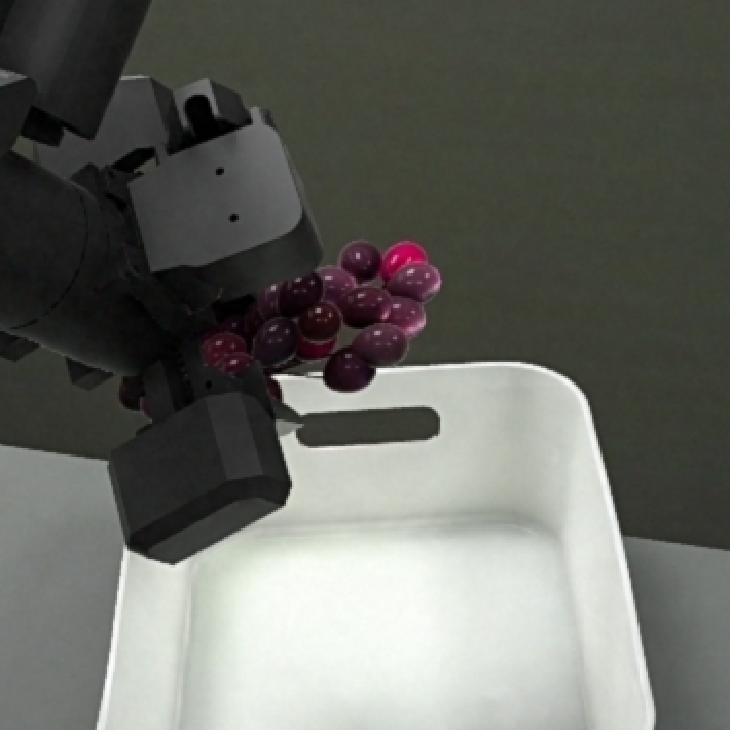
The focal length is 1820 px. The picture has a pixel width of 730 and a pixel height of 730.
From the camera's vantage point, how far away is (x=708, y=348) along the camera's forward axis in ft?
5.353

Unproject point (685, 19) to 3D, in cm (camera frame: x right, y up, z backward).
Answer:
(25.9, 27.9, -147.6)

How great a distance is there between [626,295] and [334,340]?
0.938 metres

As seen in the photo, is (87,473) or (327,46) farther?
(327,46)

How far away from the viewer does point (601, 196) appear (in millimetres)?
1584

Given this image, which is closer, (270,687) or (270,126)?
(270,126)

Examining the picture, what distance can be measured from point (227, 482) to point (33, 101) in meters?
0.144

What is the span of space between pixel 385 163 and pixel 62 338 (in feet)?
3.382

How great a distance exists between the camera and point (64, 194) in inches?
23.80

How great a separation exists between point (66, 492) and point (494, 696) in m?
0.279

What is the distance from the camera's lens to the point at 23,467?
99.9 centimetres

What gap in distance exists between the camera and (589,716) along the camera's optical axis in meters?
0.803

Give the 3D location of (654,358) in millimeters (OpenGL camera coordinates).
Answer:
(262, 6, -1655)

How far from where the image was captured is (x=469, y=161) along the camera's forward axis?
1606 mm

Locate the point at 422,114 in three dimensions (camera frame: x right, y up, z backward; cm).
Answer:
(5.1, 22.0, -159.6)

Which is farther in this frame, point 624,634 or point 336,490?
point 336,490

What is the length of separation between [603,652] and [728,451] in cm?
93.2

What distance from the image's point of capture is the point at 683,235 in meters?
1.580

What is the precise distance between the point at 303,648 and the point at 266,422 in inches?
9.42

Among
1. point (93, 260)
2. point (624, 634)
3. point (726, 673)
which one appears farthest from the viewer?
point (726, 673)

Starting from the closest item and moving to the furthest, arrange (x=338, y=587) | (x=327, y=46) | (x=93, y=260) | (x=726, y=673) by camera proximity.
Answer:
(x=93, y=260), (x=726, y=673), (x=338, y=587), (x=327, y=46)

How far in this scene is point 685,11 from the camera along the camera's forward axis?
1.472m

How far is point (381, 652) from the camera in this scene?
0.851 metres
